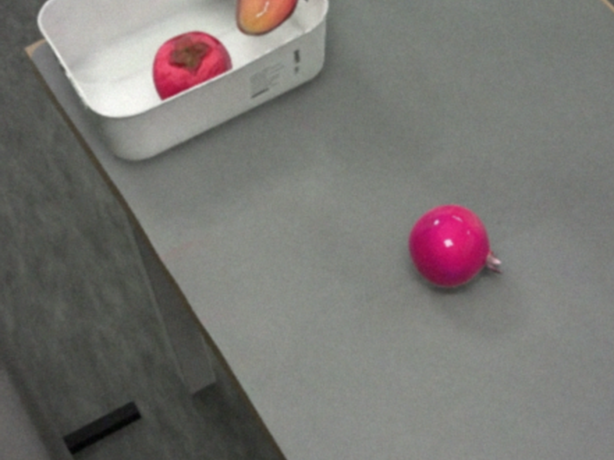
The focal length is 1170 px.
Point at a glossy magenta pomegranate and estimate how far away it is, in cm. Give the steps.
Location: (443, 255)
Edge pixels: (440, 206), (462, 284)
Apparent span = √((462 − 440)² + (284 − 206)²) = 81 px
Real span ≈ 7.7 cm
Depth = focal length × real span / apparent span = 1170 × 7.7 / 81 = 111.2 cm
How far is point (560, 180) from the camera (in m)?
1.221
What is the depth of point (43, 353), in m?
2.040
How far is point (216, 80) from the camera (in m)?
1.199
